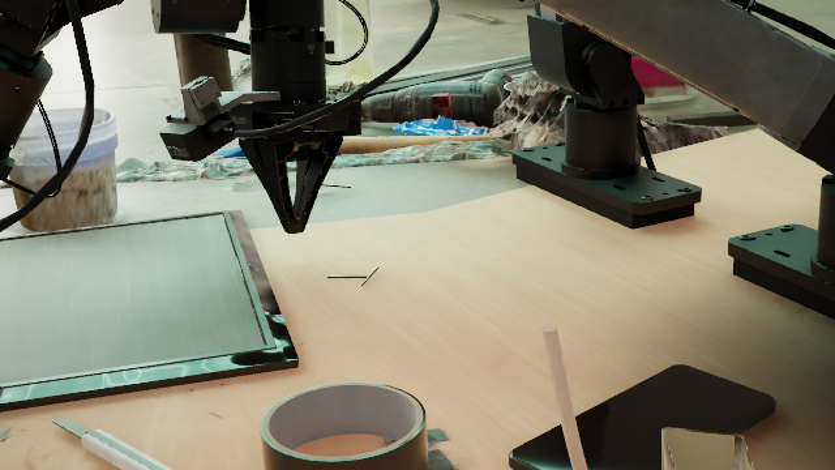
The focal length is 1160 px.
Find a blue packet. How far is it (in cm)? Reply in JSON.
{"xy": [427, 127], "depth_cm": 131.0}
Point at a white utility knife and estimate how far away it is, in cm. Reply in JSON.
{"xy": [124, 453], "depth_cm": 61.7}
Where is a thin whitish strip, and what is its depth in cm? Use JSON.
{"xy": [565, 405], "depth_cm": 29.2}
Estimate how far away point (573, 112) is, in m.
0.99
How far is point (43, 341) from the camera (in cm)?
75.9
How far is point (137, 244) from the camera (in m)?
0.93
